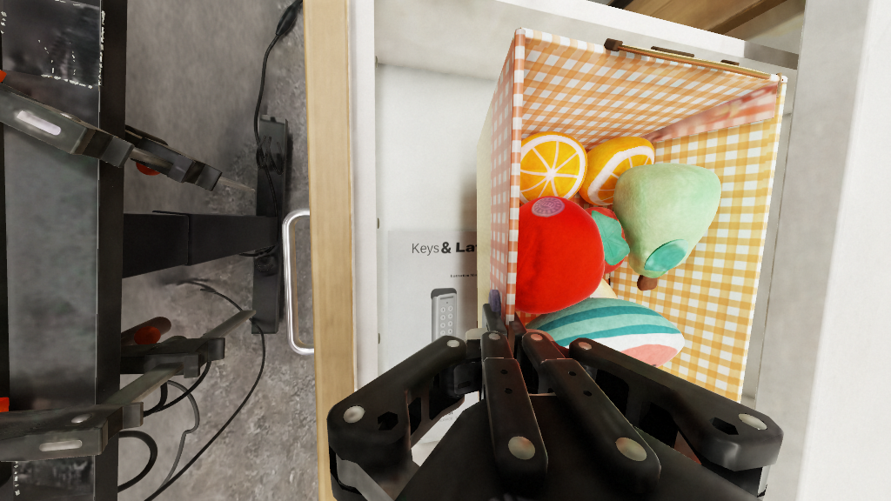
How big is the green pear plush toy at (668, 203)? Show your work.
Actual size ≈ 7.1 cm
Endpoints: (657, 163), (685, 259)
Apparent size = √((685 - 657)² + (259 - 163)²) = 100 px
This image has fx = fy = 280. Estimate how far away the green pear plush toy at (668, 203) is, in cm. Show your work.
Distance = focal length · actual size / apparent size = 280 · 7.1 / 100 = 19.9 cm
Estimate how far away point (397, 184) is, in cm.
26.1
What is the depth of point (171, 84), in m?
0.785
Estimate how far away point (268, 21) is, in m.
0.826
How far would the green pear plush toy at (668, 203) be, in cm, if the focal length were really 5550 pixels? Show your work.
Distance = focal length · actual size / apparent size = 5550 · 7.1 / 100 = 394.1 cm
